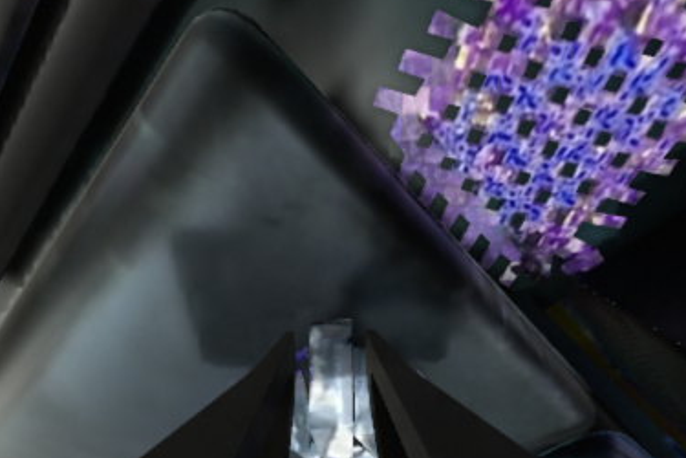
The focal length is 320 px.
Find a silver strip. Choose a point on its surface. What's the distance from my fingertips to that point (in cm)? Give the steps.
Where the fingertips would meet: pixel (330, 346), depth: about 11.7 cm
Silver strip: pixel (326, 407), depth: about 14.8 cm
Forward = object depth - fingertip depth = 14.8 - 11.7 = 3.1 cm
Right of the fingertips: about 0.0 cm
Down from the fingertips: about 3.7 cm
Distance = sqrt(forward^2 + right^2 + down^2) = sqrt(3.1^2 + 0.0^2 + 3.7^2) = 4.8 cm
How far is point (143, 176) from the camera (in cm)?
10.6
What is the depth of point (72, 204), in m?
0.33
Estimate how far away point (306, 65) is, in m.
0.27
